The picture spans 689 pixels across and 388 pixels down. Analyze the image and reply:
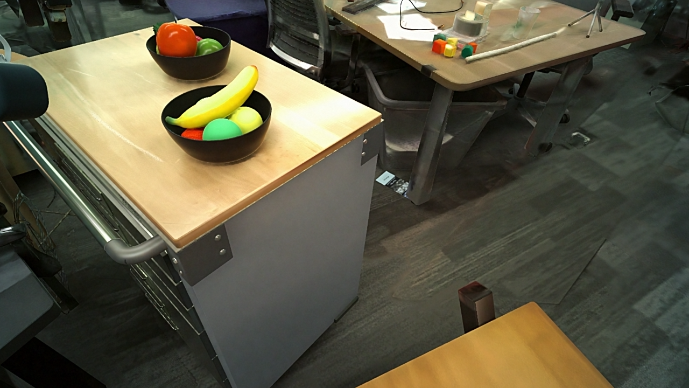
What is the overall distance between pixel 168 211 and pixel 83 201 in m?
0.148

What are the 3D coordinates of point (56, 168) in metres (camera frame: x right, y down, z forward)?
(-0.474, -0.042, 0.597)

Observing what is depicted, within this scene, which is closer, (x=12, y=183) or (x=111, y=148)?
(x=111, y=148)

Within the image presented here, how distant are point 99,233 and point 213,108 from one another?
24.0 centimetres

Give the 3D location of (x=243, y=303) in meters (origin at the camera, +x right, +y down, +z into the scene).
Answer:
(-0.191, 0.206, 0.685)

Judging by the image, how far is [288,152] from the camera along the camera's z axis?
624 mm

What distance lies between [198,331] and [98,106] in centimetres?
47.2

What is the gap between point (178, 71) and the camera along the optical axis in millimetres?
744

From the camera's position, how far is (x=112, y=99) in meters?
0.713

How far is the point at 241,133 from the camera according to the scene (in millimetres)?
573

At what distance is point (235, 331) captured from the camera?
71.4cm

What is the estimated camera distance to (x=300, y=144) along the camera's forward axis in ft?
2.106

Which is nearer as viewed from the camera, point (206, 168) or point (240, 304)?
point (206, 168)

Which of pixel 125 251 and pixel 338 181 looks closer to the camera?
pixel 125 251

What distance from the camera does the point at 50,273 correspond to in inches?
26.92

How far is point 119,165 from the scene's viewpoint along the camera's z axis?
1.894 ft

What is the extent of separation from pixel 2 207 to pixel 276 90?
63.3 cm
